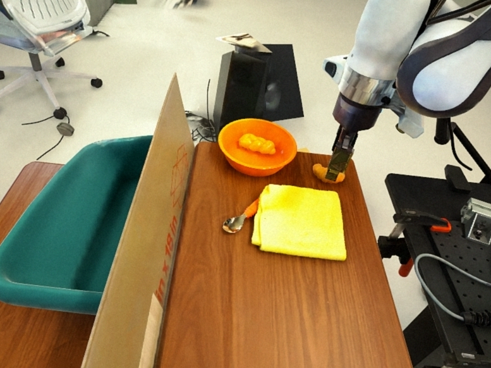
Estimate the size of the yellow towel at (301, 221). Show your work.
Physical span ≈ 15.5 cm
Edge pixels: (255, 215), (343, 227)
Span in pixels = √((343 − 255)² + (227 − 215)²) = 89 px
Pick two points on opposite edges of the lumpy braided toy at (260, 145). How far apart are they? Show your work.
Physical span ≈ 7.9 cm
Edge pixels: (240, 138), (275, 151)
Span in pixels = √((275 − 240)² + (151 − 138)²) = 37 px
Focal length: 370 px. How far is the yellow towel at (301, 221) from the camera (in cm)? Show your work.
Distance from the camera = focal length × physical span / span in pixels = 370 × 15.5 / 89 = 64.4 cm
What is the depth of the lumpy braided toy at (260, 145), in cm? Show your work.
Distance from the camera = focal length × physical span / span in pixels = 370 × 7.9 / 37 = 79.0 cm
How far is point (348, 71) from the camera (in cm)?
58.4
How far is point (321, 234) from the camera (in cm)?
63.7
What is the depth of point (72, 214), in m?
0.708
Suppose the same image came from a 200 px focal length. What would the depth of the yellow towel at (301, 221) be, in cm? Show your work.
Distance from the camera = focal length × physical span / span in pixels = 200 × 15.5 / 89 = 34.8 cm
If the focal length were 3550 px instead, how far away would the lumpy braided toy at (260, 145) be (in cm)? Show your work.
Distance from the camera = focal length × physical span / span in pixels = 3550 × 7.9 / 37 = 758.0 cm
